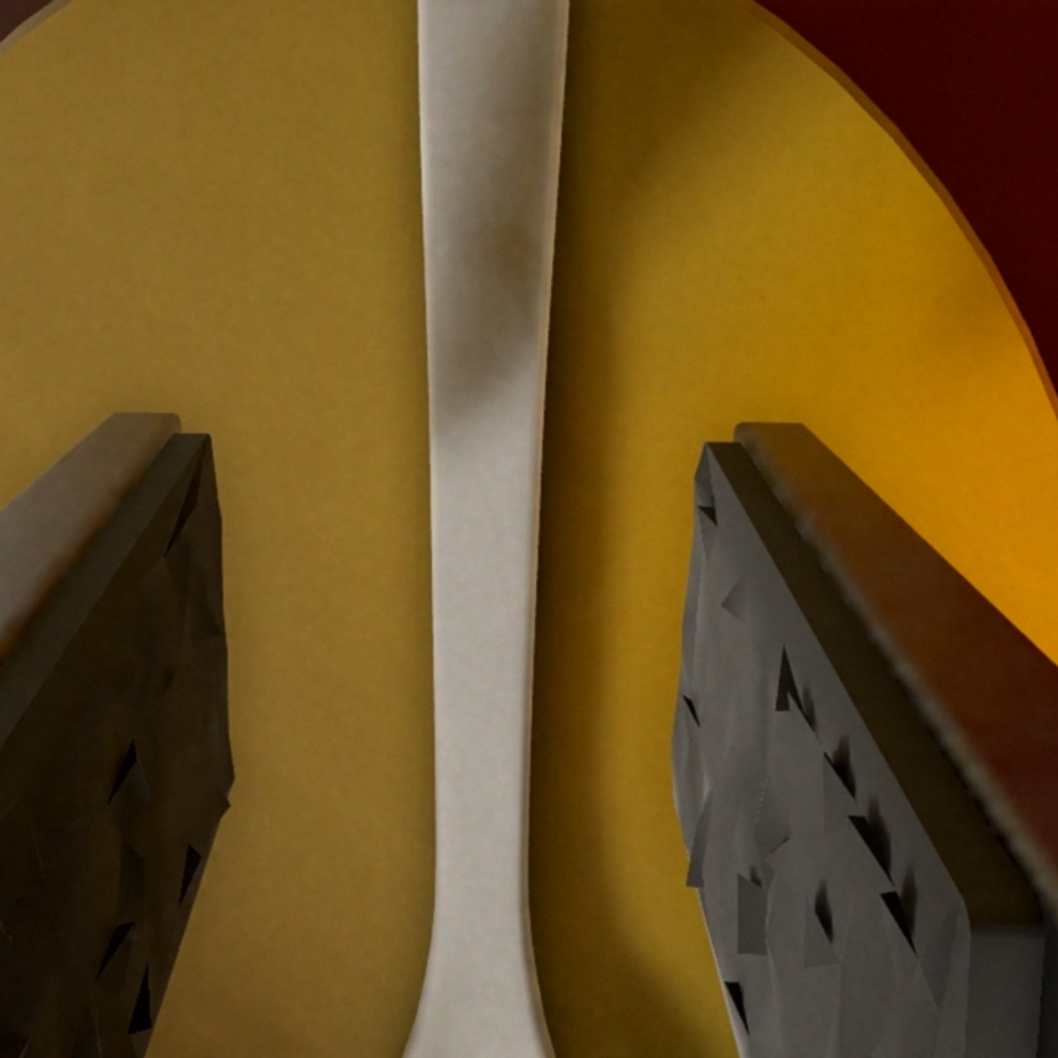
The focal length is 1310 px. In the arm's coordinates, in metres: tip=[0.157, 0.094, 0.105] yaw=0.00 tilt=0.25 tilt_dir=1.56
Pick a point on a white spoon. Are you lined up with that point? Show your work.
White spoon: pixel (490, 631)
Spot straight below the gripper: (455, 575)
Gap right in the picture ≈ 0.003 m
Gap up in the picture ≈ -0.004 m
Picture right, in the arm's axes = (cos(yaw), sin(yaw)) = (cos(0.00), sin(0.00)) = (1.000, 0.000)
Picture up, in the arm's axes = (-sin(yaw), cos(yaw)) = (0.000, 1.000)
Move = gap right · picture right + gap up · picture up = 0.003 · (1.000, 0.000) + (-0.004) · (0.000, 1.000) = (0.003, -0.004) m
Target = tip + move = (0.157, 0.094) + (0.003, -0.004) = (0.160, 0.090) m
Distance to move = √(0.003² + (-0.004)²) = 0.005 m
Lined up (within 0.02 m)? 0.005 < 0.02, so yes
